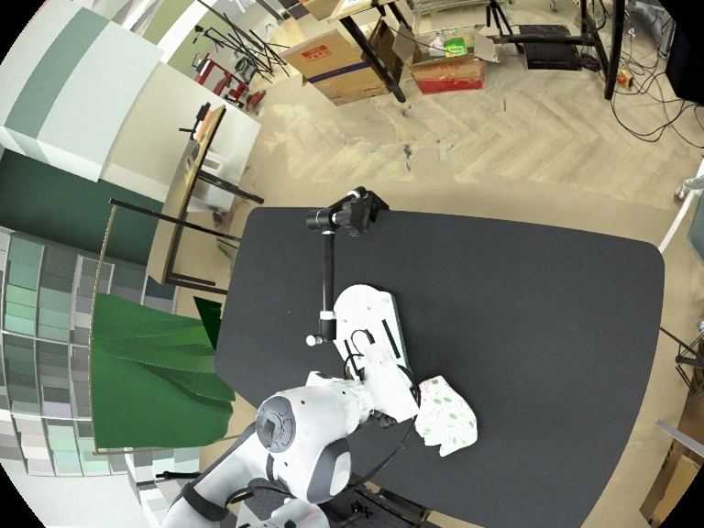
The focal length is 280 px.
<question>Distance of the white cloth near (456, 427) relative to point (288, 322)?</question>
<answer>The straight-line distance between point (288, 322) and the white cloth near (456, 427) is 54.8cm.</answer>
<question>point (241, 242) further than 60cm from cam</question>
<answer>yes</answer>
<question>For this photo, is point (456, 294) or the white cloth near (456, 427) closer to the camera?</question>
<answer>When point (456, 294) and the white cloth near (456, 427) are compared by distance to the camera, the closer is the white cloth near (456, 427).</answer>
